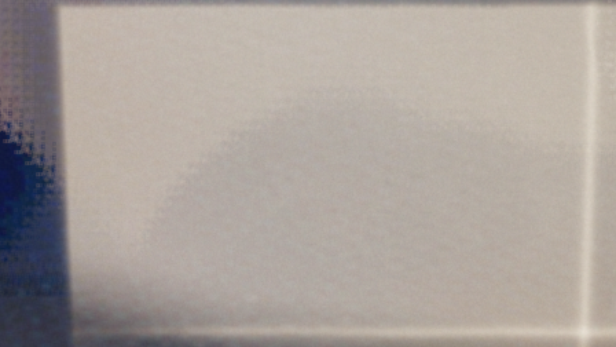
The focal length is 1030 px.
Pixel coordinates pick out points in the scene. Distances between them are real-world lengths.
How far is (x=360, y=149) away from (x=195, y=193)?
12mm

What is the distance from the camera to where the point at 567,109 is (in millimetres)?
71

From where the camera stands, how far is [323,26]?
0.07 m

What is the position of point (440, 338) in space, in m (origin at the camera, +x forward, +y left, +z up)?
(0.072, -0.009, -0.012)

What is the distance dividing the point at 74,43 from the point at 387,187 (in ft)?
0.08

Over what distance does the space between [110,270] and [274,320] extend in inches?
0.48

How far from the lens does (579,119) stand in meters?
0.07

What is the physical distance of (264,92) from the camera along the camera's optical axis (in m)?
0.07

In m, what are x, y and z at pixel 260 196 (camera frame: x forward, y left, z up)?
(0.072, 0.003, -0.002)

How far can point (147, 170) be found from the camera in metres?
0.07

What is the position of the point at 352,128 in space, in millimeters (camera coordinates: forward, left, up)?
(71, -3, 3)

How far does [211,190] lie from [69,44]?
0.55 inches

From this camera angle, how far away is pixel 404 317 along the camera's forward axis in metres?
0.07

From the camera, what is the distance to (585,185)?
7.1cm

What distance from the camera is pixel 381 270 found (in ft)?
0.24

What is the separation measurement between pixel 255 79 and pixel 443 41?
0.01 meters

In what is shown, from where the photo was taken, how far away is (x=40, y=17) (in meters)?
0.07
